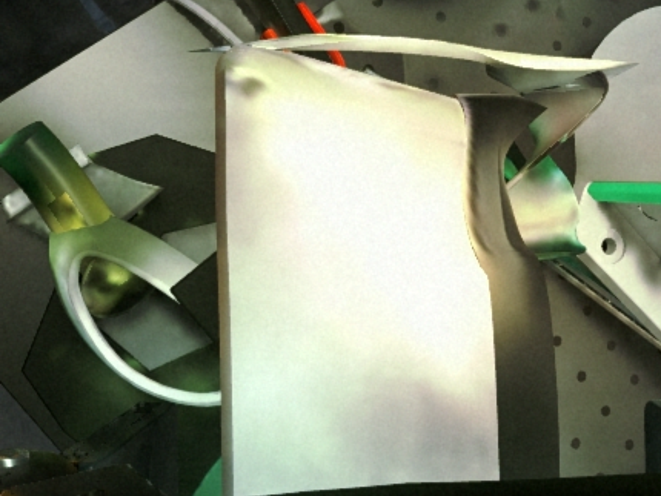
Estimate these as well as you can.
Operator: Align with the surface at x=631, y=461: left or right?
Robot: Right
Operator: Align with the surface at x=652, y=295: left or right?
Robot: Right
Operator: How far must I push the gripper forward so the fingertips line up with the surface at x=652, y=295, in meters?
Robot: 0.212 meters
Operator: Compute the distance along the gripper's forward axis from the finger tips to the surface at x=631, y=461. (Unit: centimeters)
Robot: 26.6 centimeters
